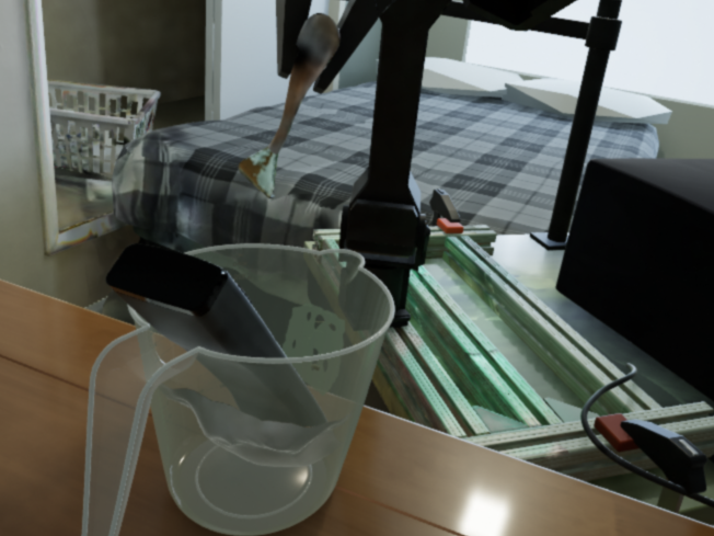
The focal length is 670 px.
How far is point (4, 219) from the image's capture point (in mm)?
1817

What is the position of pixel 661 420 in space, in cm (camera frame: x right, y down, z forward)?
(28.4, 14.1, 61.0)

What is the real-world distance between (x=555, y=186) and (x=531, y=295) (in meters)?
1.153

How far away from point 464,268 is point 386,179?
1.179 ft

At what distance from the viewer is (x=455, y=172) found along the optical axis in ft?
6.312

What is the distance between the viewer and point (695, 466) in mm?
501

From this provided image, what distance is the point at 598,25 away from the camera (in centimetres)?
95.1

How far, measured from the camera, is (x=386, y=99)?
58.2 centimetres

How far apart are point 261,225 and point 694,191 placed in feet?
3.807

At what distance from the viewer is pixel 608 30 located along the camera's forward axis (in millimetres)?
948

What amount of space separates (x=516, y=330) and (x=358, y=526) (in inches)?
18.74

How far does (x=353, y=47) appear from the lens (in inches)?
10.14

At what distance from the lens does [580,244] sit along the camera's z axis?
0.883m

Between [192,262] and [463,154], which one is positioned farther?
[463,154]

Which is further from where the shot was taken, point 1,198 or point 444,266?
point 1,198

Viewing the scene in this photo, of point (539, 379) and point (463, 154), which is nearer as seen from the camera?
point (539, 379)

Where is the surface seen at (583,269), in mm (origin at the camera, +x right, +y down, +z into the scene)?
(304, 1, 882)
